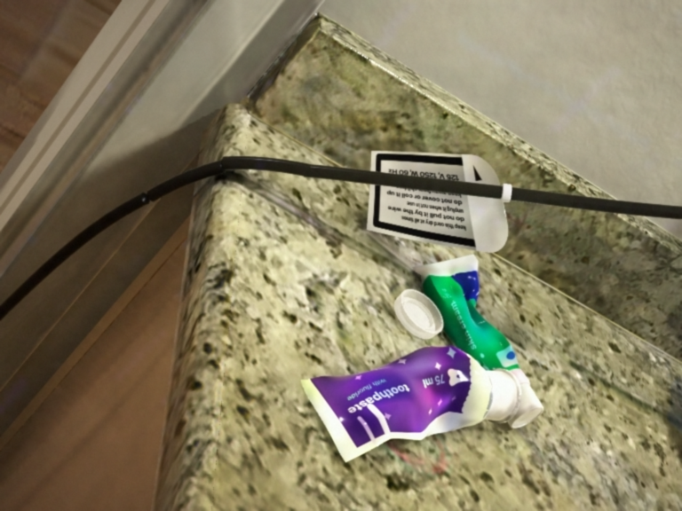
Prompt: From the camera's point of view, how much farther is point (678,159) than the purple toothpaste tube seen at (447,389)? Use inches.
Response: 5.7 inches

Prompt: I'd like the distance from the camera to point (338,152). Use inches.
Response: 29.7 inches

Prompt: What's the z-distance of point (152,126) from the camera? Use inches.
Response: 29.6 inches

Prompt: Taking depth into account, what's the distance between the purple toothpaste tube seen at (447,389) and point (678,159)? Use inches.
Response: 10.1 inches

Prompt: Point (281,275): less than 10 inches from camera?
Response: No

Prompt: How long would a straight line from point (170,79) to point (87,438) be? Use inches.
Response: 9.4 inches

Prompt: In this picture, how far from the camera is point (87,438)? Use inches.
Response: 30.5 inches

